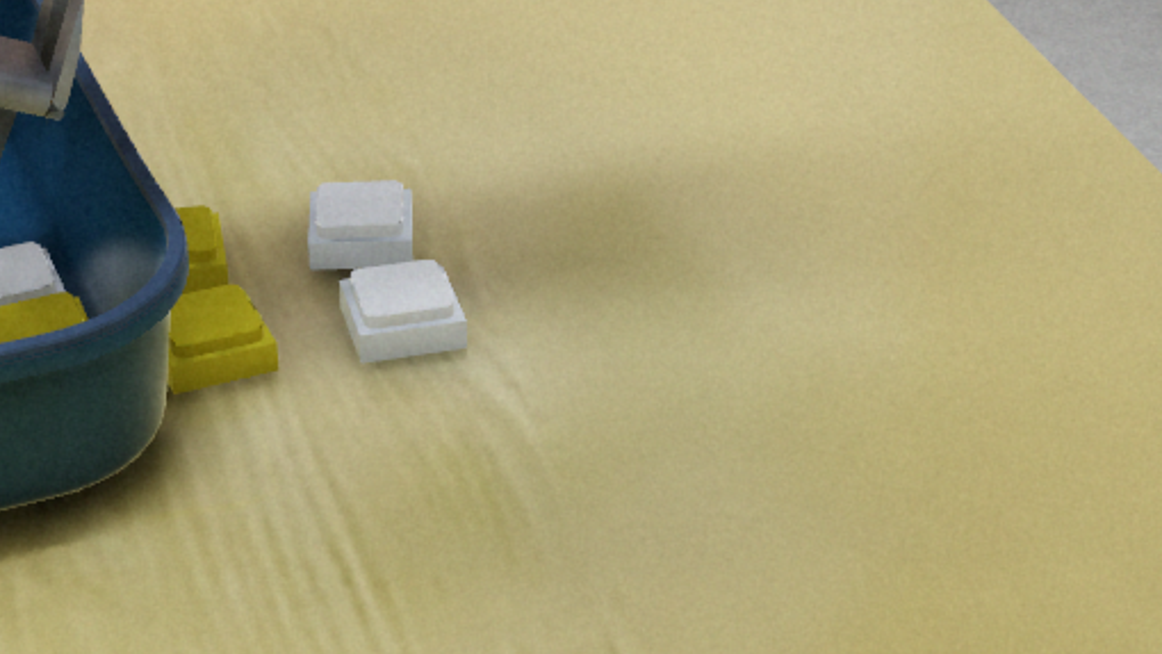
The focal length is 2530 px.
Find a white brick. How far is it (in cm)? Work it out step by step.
Position in the image: (386, 317)
Edges: (344, 318), (457, 302)
Span in the image = sqrt((457 - 344)**2 + (318 - 302)**2) = 114 px
Real span ~ 3.4 cm
Depth = focal length * real span / span in the image = 2530 * 3.4 / 114 = 75.5 cm
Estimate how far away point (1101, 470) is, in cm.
67.2
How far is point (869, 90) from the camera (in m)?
0.852
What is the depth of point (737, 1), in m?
0.911
